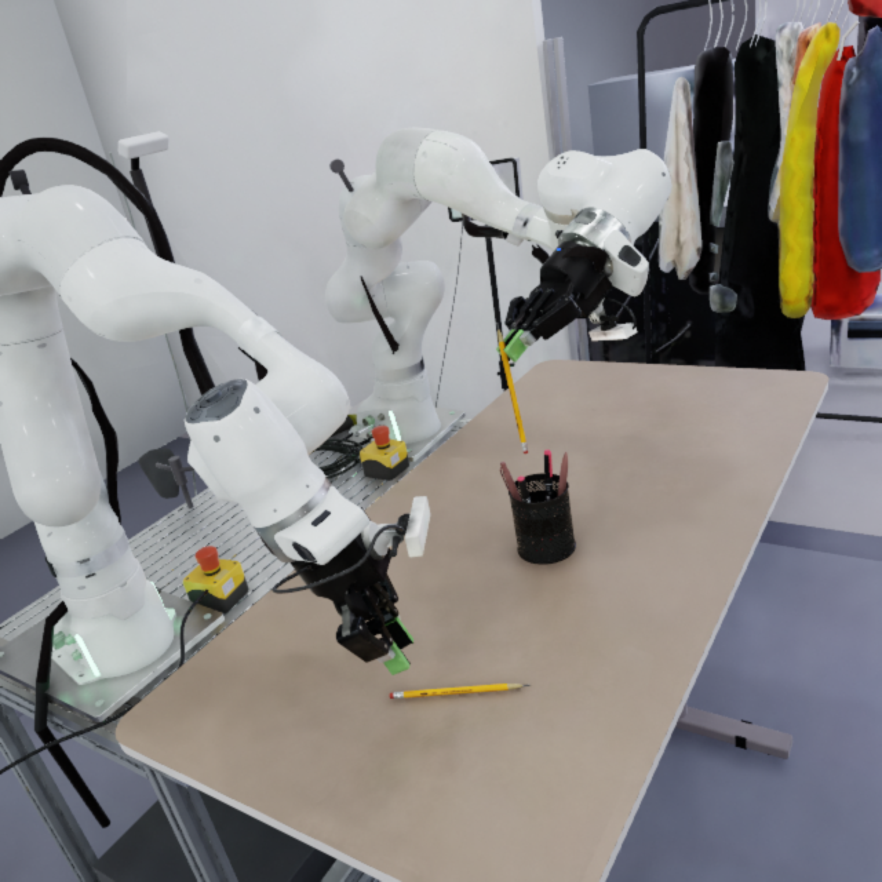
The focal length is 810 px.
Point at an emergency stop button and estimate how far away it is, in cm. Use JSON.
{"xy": [230, 589], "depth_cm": 137.4}
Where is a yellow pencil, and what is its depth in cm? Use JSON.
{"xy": [514, 686], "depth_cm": 90.2}
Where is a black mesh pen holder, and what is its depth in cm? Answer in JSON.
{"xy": [556, 554], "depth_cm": 110.6}
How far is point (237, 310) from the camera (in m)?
0.89
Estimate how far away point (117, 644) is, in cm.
121.7
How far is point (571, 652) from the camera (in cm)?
94.4
